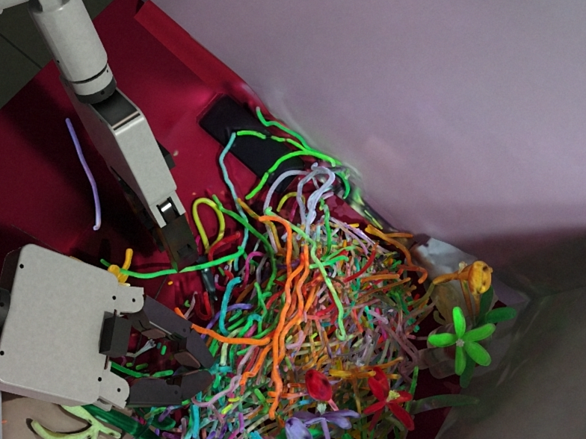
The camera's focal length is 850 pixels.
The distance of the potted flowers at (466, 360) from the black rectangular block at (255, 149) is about 44.6 cm.
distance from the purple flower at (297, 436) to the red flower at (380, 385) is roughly 13.2 cm
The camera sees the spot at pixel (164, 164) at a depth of 96.0 cm.
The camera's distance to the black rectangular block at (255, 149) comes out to 131.2 cm.
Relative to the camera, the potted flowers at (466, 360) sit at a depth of 117.5 cm.
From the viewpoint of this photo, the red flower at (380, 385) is 112.9 cm away.
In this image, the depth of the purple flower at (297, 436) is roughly 108.1 cm.
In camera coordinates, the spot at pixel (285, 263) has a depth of 120.5 cm.
